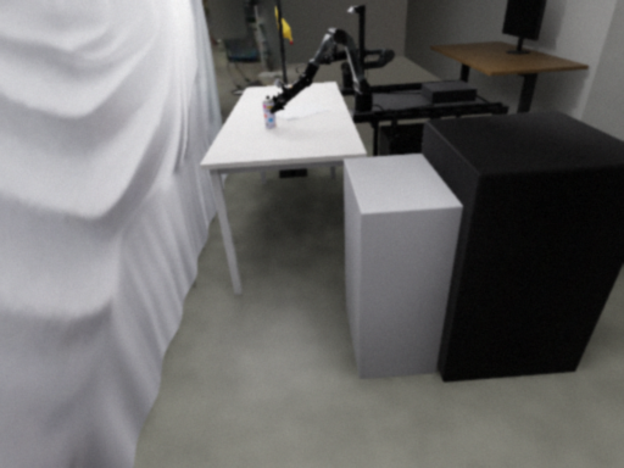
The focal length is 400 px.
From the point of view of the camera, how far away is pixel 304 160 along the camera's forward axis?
171.6 centimetres

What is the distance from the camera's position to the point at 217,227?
8.984 feet

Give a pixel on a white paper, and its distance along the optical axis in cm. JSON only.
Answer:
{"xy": [305, 109], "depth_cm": 233.8}

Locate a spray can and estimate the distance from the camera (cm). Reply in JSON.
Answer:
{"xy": [271, 124], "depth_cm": 205.3}

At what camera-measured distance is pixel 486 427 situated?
1435 millimetres

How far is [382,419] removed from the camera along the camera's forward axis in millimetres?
1481

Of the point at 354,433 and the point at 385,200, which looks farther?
the point at 354,433

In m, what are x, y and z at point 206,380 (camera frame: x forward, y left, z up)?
(1.672, 0.440, -0.612)

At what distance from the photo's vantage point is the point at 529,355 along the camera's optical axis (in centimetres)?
153.1

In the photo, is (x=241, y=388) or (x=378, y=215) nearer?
(x=378, y=215)

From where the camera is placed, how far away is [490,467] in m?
1.32

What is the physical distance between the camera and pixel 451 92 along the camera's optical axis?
7.610 feet

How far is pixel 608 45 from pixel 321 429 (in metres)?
2.54

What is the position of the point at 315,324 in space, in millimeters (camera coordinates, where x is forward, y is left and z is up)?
(1910, -15, -432)

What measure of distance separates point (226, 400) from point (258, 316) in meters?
0.47

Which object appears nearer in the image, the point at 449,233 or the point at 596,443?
the point at 449,233

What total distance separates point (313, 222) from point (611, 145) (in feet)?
5.73

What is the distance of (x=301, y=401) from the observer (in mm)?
1564

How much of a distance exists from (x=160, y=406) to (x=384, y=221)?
114.5cm
